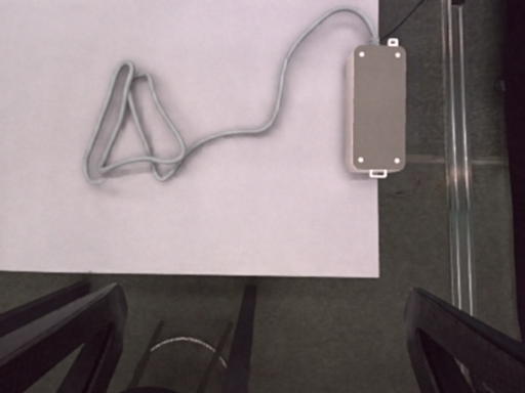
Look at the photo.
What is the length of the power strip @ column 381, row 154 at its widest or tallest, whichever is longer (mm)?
189 millimeters.
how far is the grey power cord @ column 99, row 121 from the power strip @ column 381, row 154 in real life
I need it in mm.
378 millimeters.
